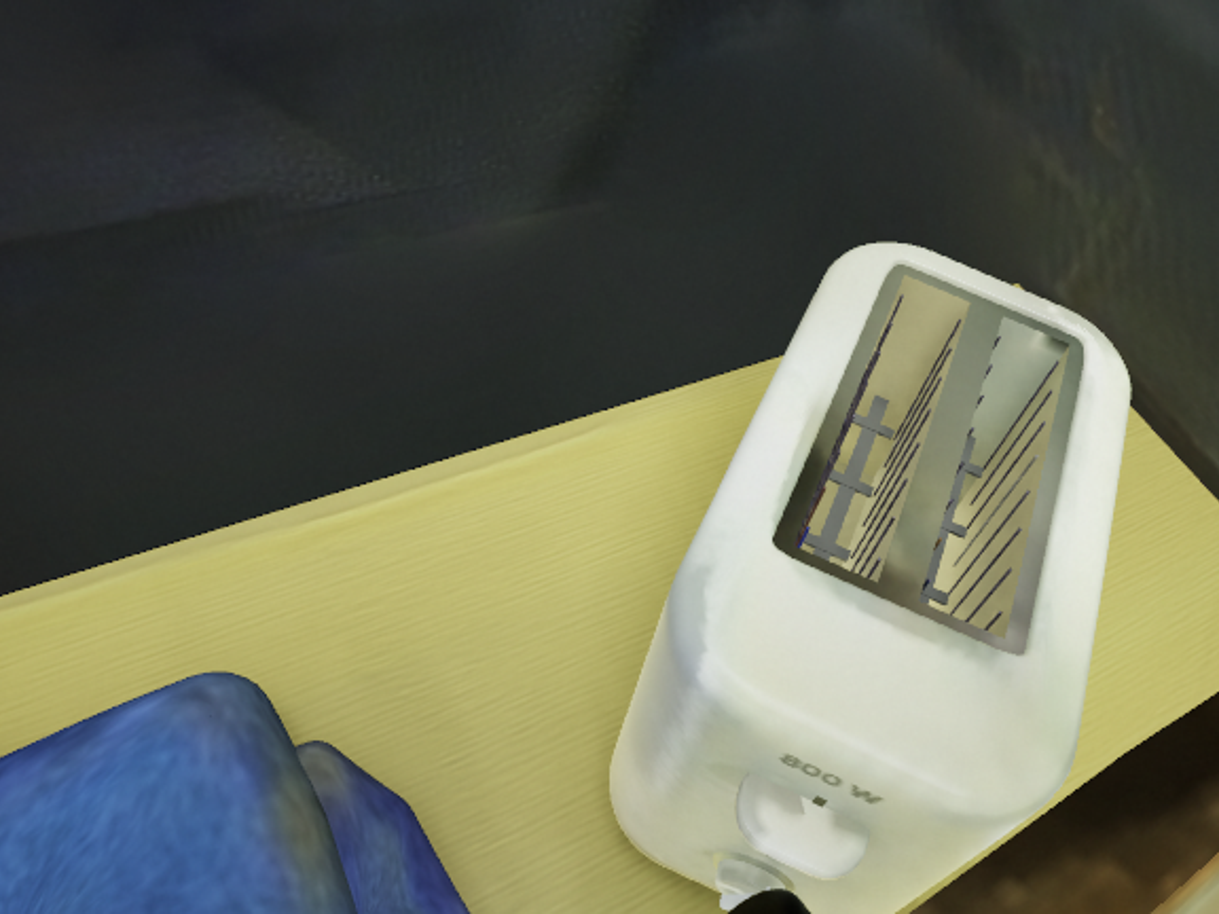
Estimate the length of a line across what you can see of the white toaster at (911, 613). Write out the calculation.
Actual size ≈ 12.7 cm
Edges: (698, 528), (1087, 684)
Size in pixels = √((1087 − 698)² + (684 − 528)²) = 419 px
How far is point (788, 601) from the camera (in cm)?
29.6
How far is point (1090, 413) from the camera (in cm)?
37.1
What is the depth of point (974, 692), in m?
0.29
